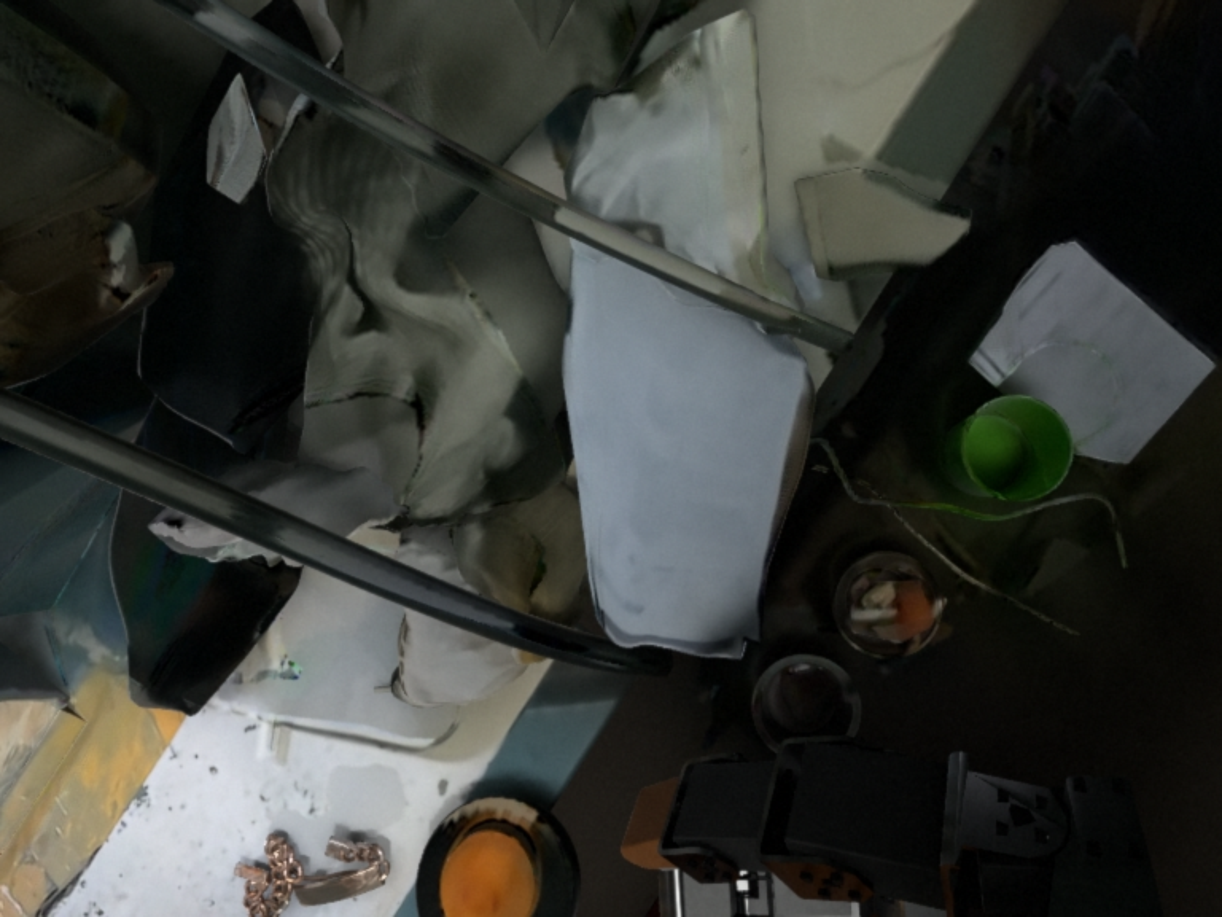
The breadth of the green cup at (1012, 451) is about 10.6 centimeters.
Taking depth into account, the chain bracelet at (333, 889) and the green cup at (1012, 451) are 64.6 centimeters apart.
